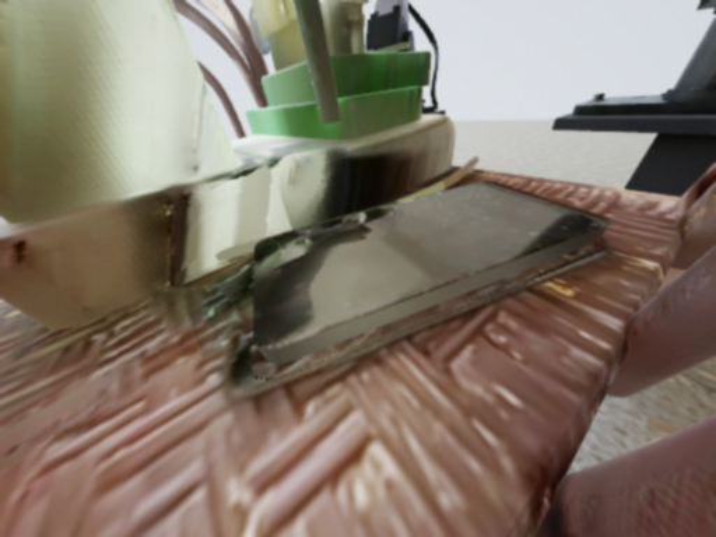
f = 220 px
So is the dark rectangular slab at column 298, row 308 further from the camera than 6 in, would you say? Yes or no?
no
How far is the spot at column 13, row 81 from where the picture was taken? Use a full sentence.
The range from the camera to the spot at column 13, row 81 is 3.1 in.
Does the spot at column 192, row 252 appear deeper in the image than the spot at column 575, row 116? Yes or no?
no
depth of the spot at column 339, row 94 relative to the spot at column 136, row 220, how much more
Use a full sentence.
The additional distance from the camera to the spot at column 339, row 94, beyond the spot at column 136, row 220, is 2.4 in.
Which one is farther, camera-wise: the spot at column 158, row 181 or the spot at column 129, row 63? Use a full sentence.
Of the two, the spot at column 158, row 181 and the spot at column 129, row 63, the farther is the spot at column 158, row 181.
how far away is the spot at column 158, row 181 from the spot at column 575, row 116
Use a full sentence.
The straight-line distance between the spot at column 575, row 116 and the spot at column 158, row 181 is 16.2 in.
